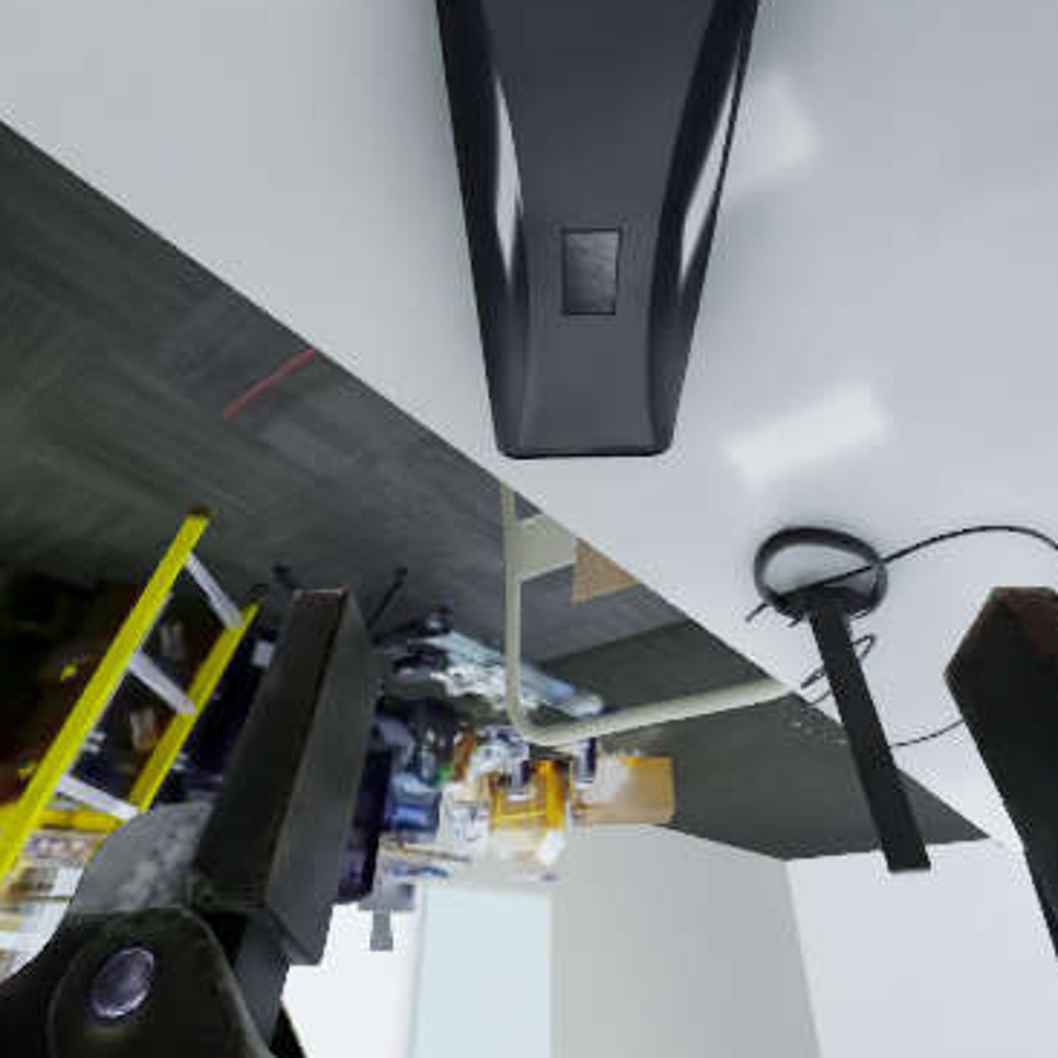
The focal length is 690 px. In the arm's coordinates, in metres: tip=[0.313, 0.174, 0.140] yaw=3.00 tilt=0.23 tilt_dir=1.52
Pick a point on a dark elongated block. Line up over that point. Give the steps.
Dark elongated block: at (608, 137)
Where the gripper would land: (627, 299)
Error right in the image: about -0.006 m
Error up in the image: about 0.034 m
Image right, in the arm's axes = (cos(yaw), sin(yaw)) = (cos(3.00), sin(3.00)) = (-0.990, 0.141)
Image up, in the arm's axes = (-sin(yaw), cos(yaw)) = (-0.141, -0.990)
Move = error right * image right + error up * image up = -0.006 * (-0.990, 0.141) + 0.034 * (-0.141, -0.990) = (0.001, -0.035) m
Goal = tip + move = (0.313, 0.174) + (0.001, -0.035) = (0.314, 0.139) m
Length of the move = sqrt(0.001^2 + (-0.035)^2) = 0.035 m
Lined up before the move (within 0.02 m)? 0.035 >= 0.02, so no
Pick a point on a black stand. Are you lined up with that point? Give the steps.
Black stand: at (900, 859)
Where the gripper would land: (627, 299)
Error right in the image: about 0.096 m
Error up in the image: about -0.161 m
Image right, in the arm's axes = (cos(yaw), sin(yaw)) = (cos(3.00), sin(3.00)) = (-0.990, 0.141)
Image up, in the arm's axes = (-sin(yaw), cos(yaw)) = (-0.141, -0.990)
Move = error right * image right + error up * image up = 0.096 * (-0.990, 0.141) + (-0.161) * (-0.141, -0.990) = (-0.072, 0.173) m
Goal = tip + move = (0.313, 0.174) + (-0.072, 0.173) = (0.241, 0.347) m
Length of the move = sqrt((-0.072)^2 + 0.173^2) = 0.187 m
Lined up (within 0.02 m)? 0.187 >= 0.02, so no
